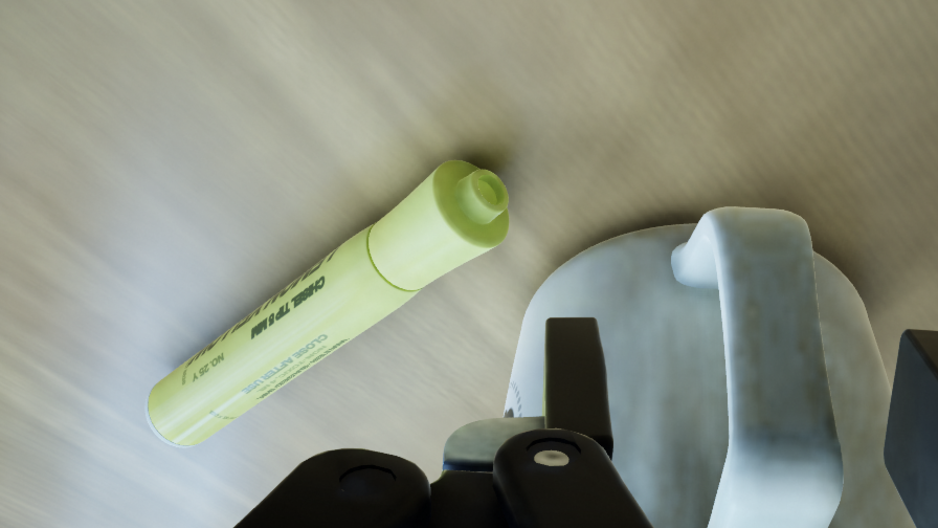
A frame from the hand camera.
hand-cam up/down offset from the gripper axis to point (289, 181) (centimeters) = 0.8 up
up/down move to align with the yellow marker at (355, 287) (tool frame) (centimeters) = 1.2 down
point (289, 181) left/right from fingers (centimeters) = 7.8 to the left
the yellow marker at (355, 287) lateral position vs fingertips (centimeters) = 6.5 to the left
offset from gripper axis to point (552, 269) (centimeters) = 2.5 to the left and 1.6 down
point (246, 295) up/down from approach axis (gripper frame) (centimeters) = 2.6 down
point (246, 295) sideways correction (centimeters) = 9.4 to the left
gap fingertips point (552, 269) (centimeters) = 9.2
